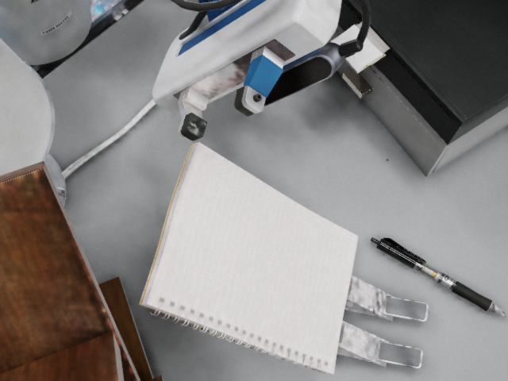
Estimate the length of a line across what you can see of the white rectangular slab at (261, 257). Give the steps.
Physical span ≈ 13.1 cm
Edges: (234, 340), (283, 194)
Span in pixels = √((283 - 234)² + (340 - 194)²) = 154 px
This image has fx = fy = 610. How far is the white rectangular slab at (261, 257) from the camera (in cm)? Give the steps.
Distance from the camera = focal length × physical span / span in pixels = 610 × 13.1 / 154 = 51.9 cm
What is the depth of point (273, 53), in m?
0.46
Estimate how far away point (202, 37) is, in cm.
53.6
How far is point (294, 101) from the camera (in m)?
0.70
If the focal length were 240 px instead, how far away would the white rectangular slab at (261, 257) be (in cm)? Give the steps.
Distance from the camera = focal length × physical span / span in pixels = 240 × 13.1 / 154 = 20.4 cm
